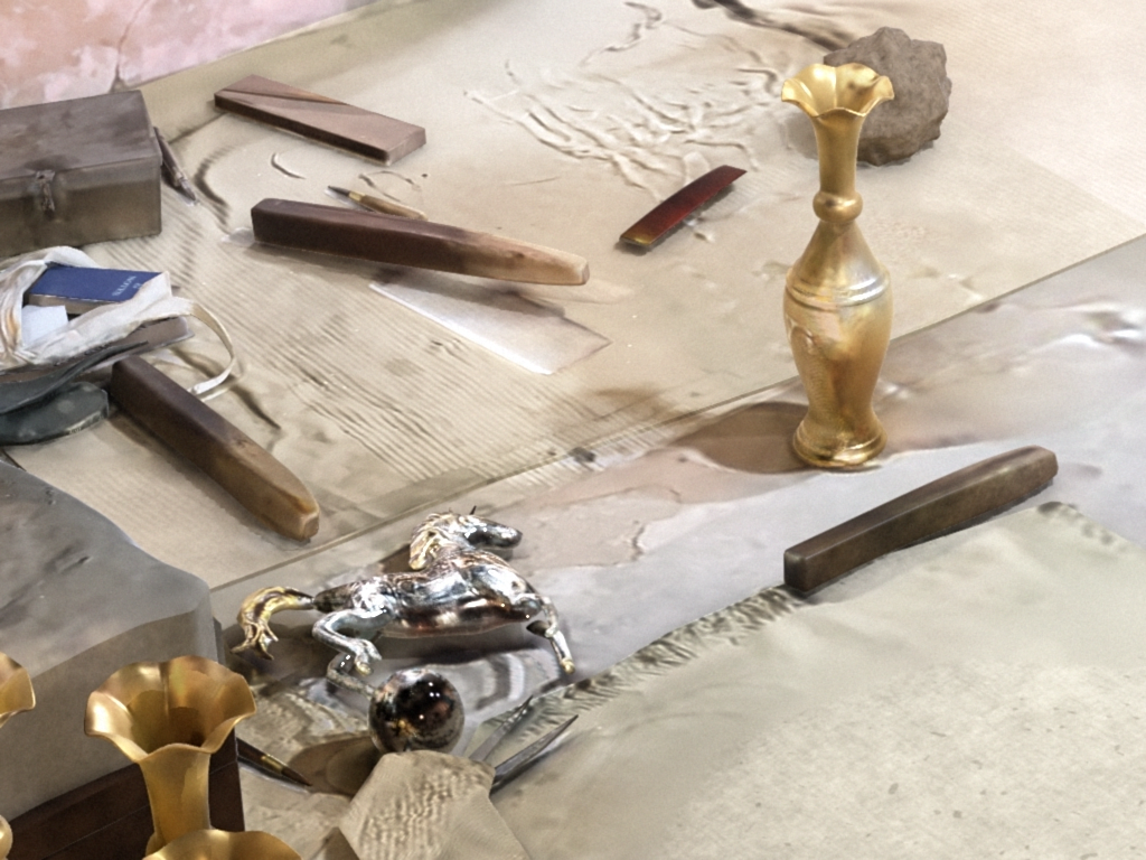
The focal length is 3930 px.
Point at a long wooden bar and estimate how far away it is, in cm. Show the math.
Position in the image: (247, 464)
Edges: (198, 468), (234, 425)
Size in the image = sqrt((234 - 198)**2 + (468 - 425)**2) = 56 px
True size ~ 4.1 cm
Depth = focal length * true size / size in the image = 3930 * 4.1 / 56 = 287.7 cm
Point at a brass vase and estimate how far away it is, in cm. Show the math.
Position in the image: (839, 262)
Edges: (837, 67), (837, 465)
Size in the image = 465 - 67 = 398 px
True size ~ 29.9 cm
Depth = focal length * true size / size in the image = 3930 * 29.9 / 398 = 295.2 cm
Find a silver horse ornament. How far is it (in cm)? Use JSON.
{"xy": [481, 594], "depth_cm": 270.6}
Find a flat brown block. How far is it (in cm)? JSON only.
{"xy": [323, 121], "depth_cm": 338.5}
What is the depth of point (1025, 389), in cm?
298.8
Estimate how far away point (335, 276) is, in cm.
318.0
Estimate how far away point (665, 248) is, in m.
3.197
